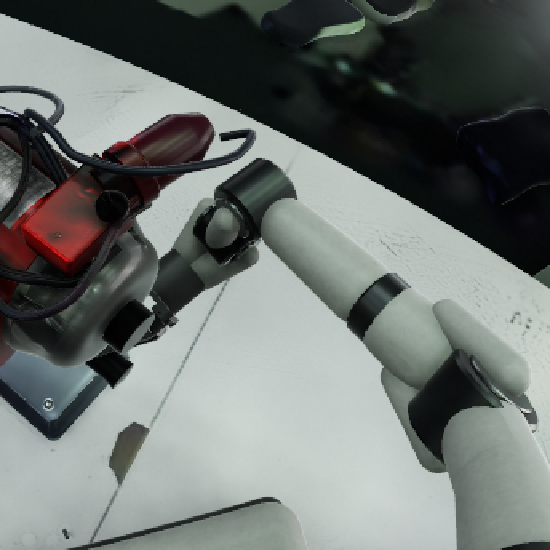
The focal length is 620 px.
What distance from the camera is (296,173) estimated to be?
1133mm

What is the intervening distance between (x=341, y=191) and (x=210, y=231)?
586mm

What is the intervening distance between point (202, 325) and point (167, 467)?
23.0 cm

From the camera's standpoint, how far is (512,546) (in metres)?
0.266

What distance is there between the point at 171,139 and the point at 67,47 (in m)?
0.864

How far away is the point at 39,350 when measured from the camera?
44.7cm

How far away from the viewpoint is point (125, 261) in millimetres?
443

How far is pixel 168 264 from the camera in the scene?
635 mm

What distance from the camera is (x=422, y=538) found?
35.79 inches

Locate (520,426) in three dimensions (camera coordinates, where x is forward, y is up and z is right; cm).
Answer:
(38.8, -9.7, 16.7)

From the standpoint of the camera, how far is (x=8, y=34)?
1.122m

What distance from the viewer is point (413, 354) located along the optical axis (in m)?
0.482

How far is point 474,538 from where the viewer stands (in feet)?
0.991

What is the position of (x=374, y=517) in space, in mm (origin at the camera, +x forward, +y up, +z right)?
(904, -371, 160)

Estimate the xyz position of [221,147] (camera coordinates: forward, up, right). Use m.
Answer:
(1.116, 0.233, -0.095)

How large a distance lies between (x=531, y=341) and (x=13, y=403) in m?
0.922
